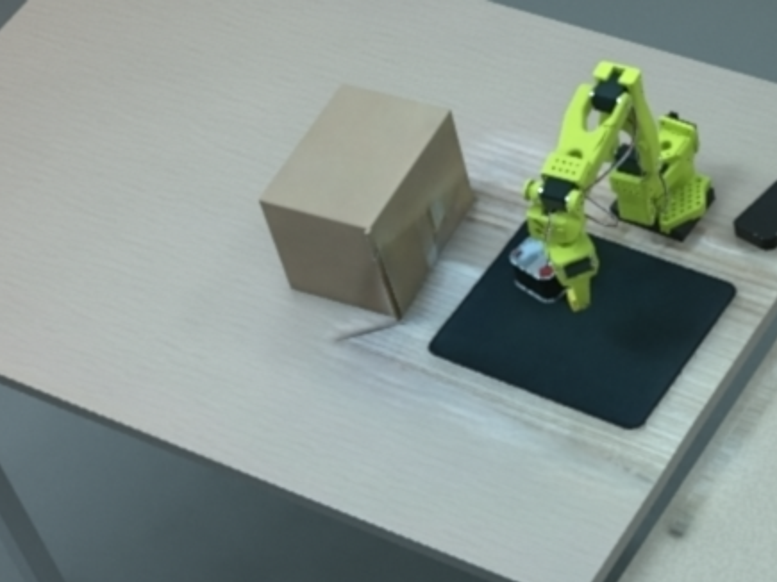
Would you say the brown cardboard box at 363,236 is wider than 9 centimetres? (Y/N)
Y.
How far does the black mat at 636,320 lie from the point of view of this shot? Roughly is fine. Don't use digits.
Two hundred seventy-two centimetres.
